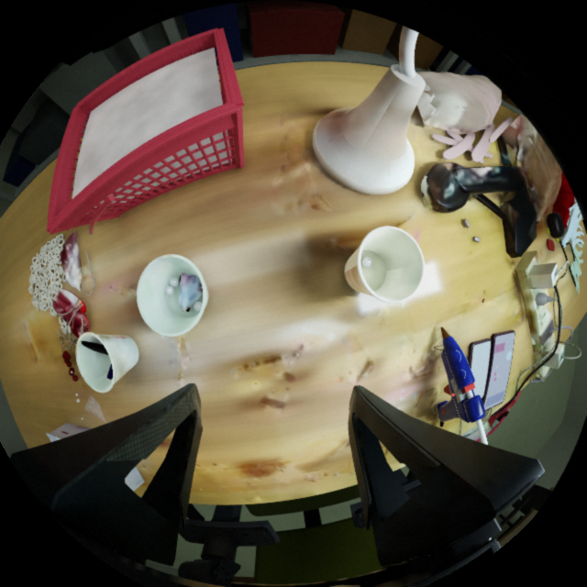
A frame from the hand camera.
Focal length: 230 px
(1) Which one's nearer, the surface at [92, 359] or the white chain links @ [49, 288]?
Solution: surface at [92, 359]
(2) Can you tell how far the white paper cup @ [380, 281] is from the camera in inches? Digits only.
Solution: 10.3
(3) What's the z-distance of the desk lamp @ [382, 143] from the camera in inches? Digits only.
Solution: 8.2
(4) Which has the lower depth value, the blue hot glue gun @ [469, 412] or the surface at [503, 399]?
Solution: blue hot glue gun @ [469, 412]
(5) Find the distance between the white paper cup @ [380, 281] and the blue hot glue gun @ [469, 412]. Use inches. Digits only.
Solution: 7.9
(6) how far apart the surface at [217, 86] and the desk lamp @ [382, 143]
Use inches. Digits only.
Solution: 7.8
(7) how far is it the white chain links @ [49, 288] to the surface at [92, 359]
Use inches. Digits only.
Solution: 8.0
